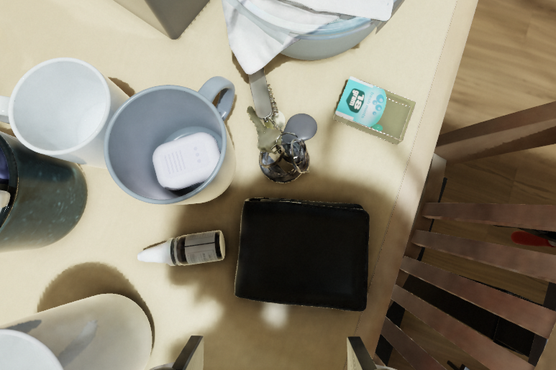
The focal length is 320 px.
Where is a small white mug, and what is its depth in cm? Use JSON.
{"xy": [47, 102], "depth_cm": 27.4}
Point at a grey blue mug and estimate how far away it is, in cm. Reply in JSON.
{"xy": [185, 111], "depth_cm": 27.9}
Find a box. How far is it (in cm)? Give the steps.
Position in the image: (367, 104)
Edge pixels: (341, 97), (408, 124)
Apparent size = sqrt((408 - 341)^2 + (124 - 97)^2) = 72 px
True size: about 6.9 cm
Depth = focal length * true size / apparent size = 320 * 6.9 / 72 = 30.7 cm
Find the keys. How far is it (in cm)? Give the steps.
Position in the image: (271, 137)
Edge pixels: (256, 129), (312, 116)
Apparent size = sqrt((312 - 256)^2 + (129 - 116)^2) = 57 px
True size: about 5.7 cm
Depth = focal length * true size / apparent size = 320 * 5.7 / 57 = 32.0 cm
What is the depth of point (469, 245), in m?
0.375
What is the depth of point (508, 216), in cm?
33.8
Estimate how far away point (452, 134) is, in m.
0.481
